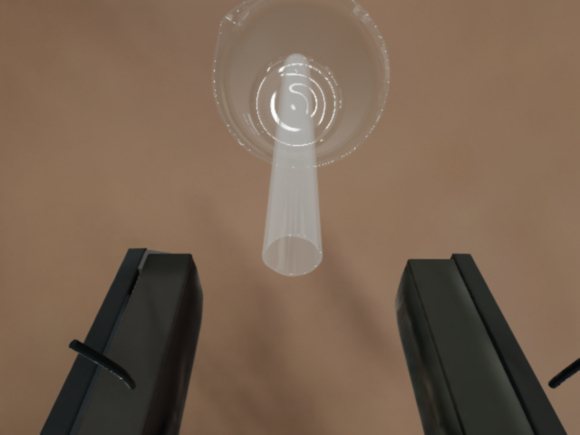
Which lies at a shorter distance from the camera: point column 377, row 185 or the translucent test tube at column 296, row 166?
the translucent test tube at column 296, row 166

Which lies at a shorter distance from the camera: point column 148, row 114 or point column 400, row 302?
point column 400, row 302

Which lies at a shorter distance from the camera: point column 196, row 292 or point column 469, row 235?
point column 196, row 292

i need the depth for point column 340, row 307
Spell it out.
twenty-nine centimetres

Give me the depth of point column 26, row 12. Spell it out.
twenty-four centimetres

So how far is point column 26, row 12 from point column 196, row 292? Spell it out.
twenty-seven centimetres

